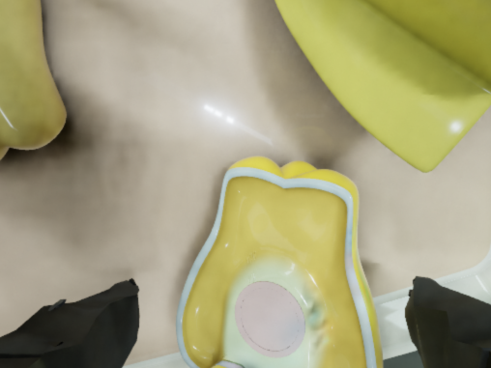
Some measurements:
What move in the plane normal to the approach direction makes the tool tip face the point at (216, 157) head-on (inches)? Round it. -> left: 1, up: 1
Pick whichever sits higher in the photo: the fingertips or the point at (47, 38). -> the point at (47, 38)
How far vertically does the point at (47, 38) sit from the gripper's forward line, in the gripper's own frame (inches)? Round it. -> up: 2
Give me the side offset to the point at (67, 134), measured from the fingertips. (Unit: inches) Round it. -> left: 2
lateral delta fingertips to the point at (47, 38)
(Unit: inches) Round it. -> left: 2
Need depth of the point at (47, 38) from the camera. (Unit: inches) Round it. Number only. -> 3
